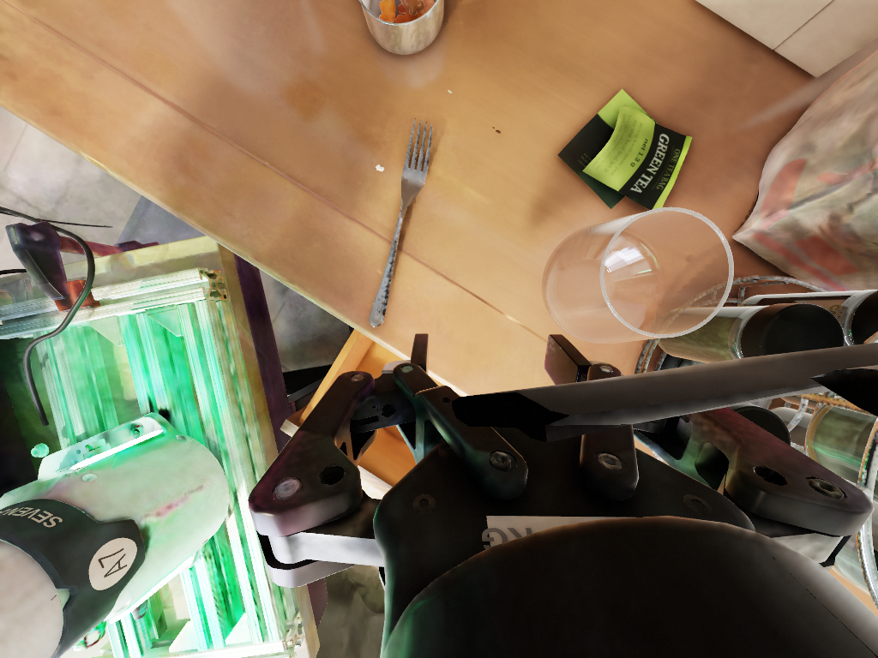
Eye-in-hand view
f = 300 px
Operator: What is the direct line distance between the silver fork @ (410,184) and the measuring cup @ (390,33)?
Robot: 11.4 cm
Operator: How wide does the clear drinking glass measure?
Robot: 7.1 cm
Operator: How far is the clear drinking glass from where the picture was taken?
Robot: 24.3 cm
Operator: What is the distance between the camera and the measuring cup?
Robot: 24.5 cm
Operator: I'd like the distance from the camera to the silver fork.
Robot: 27.1 cm
